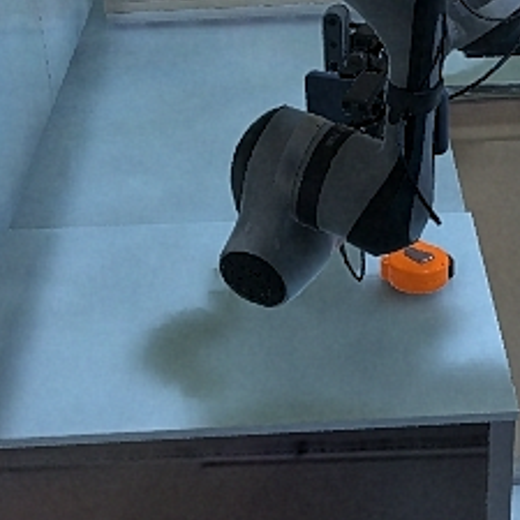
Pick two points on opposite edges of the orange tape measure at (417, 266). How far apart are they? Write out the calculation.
True size ≈ 8.0 cm
Edges: (381, 266), (455, 266)
Size in pixels = 455 - 381 = 74 px
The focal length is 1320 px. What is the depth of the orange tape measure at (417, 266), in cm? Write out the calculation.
Depth = focal length × true size / size in pixels = 1320 × 8.0 / 74 = 142.7 cm
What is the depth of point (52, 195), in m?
1.715
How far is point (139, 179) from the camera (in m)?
1.746
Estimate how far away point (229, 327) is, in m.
1.389
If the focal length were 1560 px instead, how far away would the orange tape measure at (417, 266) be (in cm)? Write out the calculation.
Depth = focal length × true size / size in pixels = 1560 × 8.0 / 74 = 168.6 cm
